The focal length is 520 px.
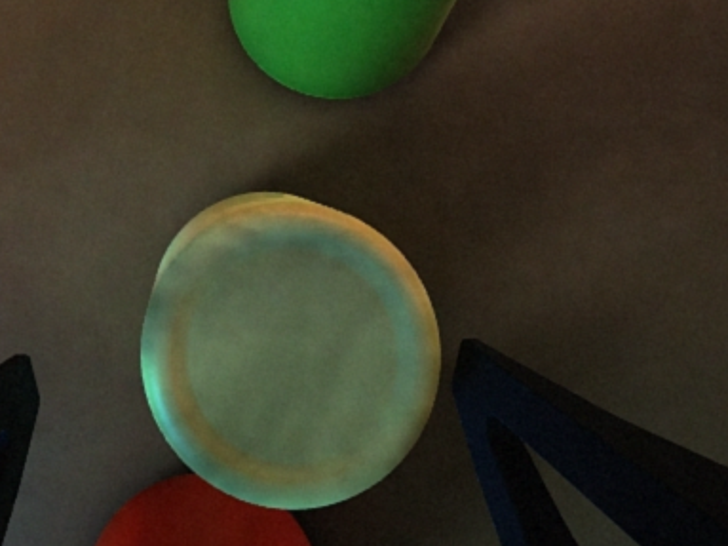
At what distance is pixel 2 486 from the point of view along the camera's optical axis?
0.287 feet

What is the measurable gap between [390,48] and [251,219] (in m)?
0.09

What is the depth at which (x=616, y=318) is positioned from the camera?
0.21 meters

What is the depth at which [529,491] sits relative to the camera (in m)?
0.11

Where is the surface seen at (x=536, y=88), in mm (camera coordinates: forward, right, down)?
(199, 58, -68)

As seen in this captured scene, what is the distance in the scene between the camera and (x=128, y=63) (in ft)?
0.53

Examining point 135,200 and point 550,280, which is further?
point 550,280

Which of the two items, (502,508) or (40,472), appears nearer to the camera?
(502,508)

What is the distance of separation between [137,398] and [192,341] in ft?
0.31

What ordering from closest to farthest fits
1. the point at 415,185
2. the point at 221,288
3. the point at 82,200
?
the point at 221,288
the point at 82,200
the point at 415,185

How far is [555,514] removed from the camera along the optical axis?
105 millimetres

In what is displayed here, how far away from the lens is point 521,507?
104 mm

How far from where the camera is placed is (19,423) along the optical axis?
93 mm

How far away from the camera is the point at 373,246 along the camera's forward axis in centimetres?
9.7

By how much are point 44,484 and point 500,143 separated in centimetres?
19.6

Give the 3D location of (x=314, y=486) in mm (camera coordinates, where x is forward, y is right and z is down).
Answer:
(96, -10, 36)

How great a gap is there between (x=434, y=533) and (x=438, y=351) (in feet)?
0.38
